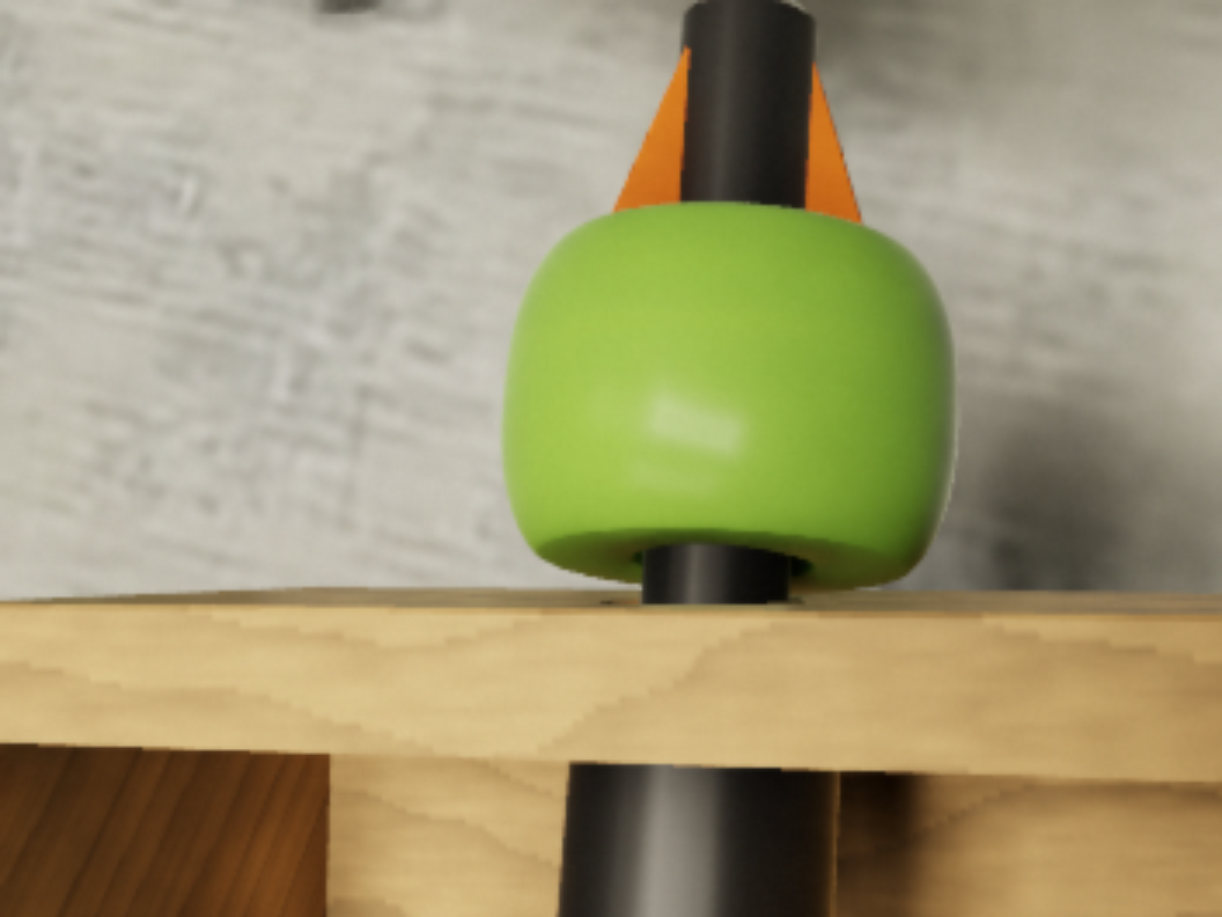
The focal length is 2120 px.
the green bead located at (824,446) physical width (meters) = 0.027
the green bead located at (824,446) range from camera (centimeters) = 12.1
